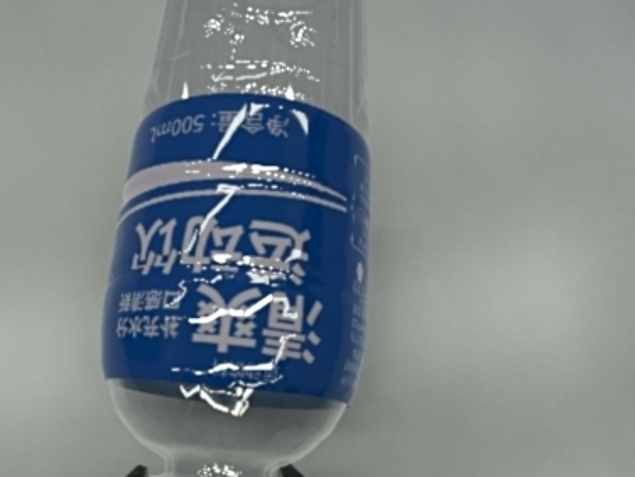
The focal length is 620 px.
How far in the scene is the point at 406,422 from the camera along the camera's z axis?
0.651ft

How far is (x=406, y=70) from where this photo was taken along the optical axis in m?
0.240

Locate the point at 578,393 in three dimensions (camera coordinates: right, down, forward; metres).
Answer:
(0.095, 0.055, 0.209)

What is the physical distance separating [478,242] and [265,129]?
112 mm

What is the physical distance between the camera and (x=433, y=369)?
205 mm

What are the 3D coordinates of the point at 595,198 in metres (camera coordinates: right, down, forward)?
(0.112, -0.015, 0.234)

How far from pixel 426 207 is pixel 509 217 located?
3.3 cm

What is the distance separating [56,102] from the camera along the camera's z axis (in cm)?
21.7

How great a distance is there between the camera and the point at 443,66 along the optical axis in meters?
0.243

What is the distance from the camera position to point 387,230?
0.715 feet

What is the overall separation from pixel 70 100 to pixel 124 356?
5.10 inches

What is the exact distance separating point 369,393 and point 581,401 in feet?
0.263

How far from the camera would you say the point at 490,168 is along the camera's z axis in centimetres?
23.1

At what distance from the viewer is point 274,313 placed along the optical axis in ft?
0.412
